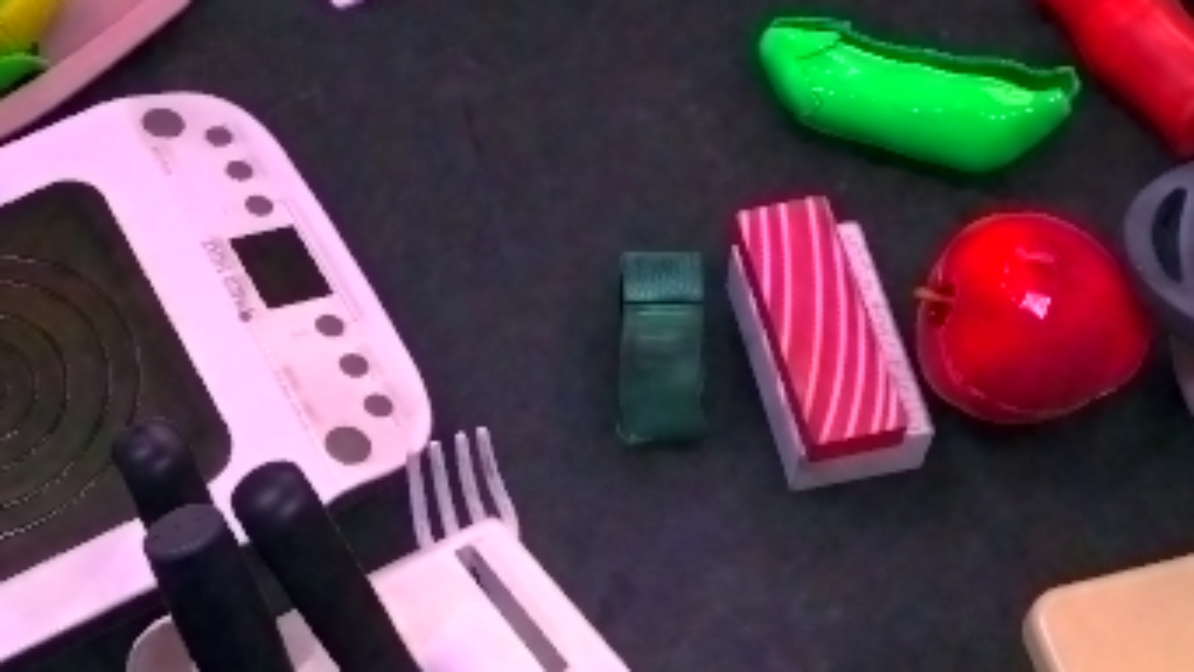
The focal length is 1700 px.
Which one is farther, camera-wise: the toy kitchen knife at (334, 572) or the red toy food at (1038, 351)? The red toy food
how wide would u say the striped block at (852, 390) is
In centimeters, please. Approximately 2.7 cm
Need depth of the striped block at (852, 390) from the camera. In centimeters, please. Approximately 43.9 cm
